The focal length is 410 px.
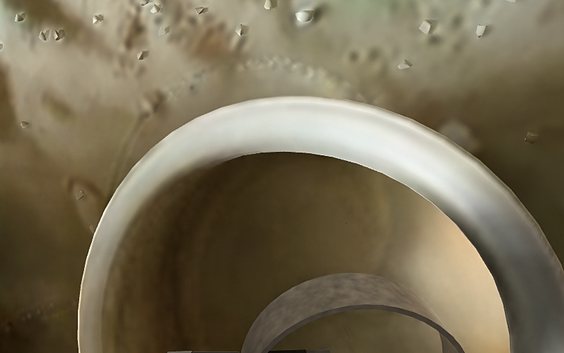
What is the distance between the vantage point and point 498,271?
9.1 cm

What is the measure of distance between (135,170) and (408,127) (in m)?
0.08

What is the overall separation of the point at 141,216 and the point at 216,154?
3.2 centimetres

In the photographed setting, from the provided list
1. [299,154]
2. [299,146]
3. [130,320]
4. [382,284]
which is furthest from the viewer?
[299,154]

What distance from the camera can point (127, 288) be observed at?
0.425 feet

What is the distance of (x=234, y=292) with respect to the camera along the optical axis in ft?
0.55

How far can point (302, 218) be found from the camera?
0.16m

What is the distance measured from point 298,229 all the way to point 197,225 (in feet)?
0.13

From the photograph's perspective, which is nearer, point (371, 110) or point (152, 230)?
point (371, 110)

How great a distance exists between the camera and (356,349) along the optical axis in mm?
155

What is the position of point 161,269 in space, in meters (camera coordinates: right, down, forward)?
(-0.047, 0.036, 0.156)

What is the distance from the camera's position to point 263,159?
155 millimetres

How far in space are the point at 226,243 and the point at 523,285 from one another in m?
0.11

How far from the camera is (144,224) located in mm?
125

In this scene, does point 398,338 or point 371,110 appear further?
point 398,338

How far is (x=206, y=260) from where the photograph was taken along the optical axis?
6.54 inches

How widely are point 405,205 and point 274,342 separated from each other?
0.277 ft

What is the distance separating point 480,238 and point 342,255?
2.81 inches

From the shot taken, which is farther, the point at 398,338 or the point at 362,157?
the point at 398,338

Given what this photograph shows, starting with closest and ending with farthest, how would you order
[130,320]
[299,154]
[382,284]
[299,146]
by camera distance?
[382,284]
[299,146]
[130,320]
[299,154]

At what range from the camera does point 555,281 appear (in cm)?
8.5

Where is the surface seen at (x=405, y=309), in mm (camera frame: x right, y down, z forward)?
(22, 24, 75)

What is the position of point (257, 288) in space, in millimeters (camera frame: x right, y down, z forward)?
(-10, 46, 167)
